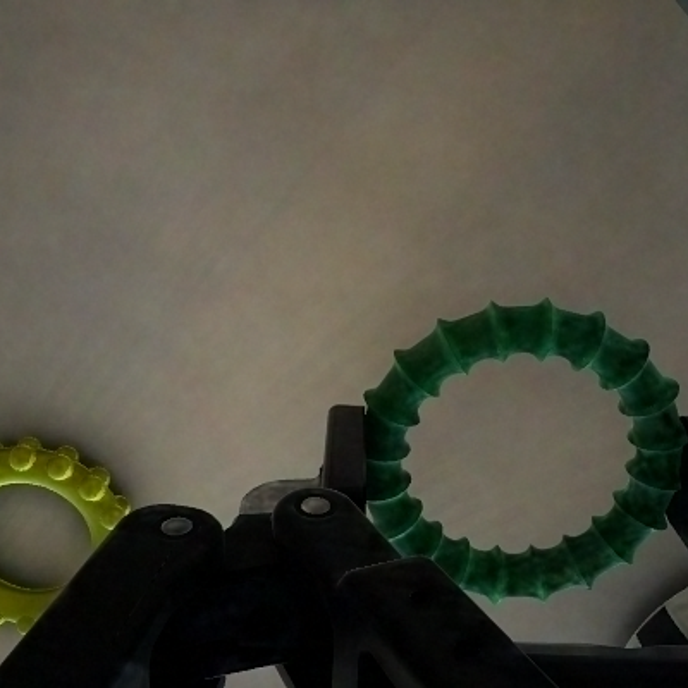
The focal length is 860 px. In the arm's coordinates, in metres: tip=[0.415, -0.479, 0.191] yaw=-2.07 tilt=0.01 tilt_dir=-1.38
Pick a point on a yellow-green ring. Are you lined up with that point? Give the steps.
Yellow-green ring: at (26, 604)
Going straight down, the gripper lands at: (455, 310)
Gap right in the picture ≈ -0.135 m
Gap up in the picture ≈ -0.102 m
Picture right, in the arm's axes = (cos(yaw), sin(yaw)) = (cos(-2.07), sin(-2.07)) = (-0.479, -0.878)
Picture up, in the arm's axes = (-sin(yaw), cos(yaw)) = (0.878, -0.479)
Move = gap right · picture right + gap up · picture up = -0.135 · (-0.479, -0.878) + (-0.102) · (0.878, -0.479) = (-0.025, 0.167) m
New position = tip + move = (0.415, -0.479) + (-0.025, 0.167) = (0.390, -0.312) m
Length of the move = √((-0.025)² + 0.167²) = 0.169 m
Lined up (within 0.02 m)? 0.169 ≥ 0.02, so no
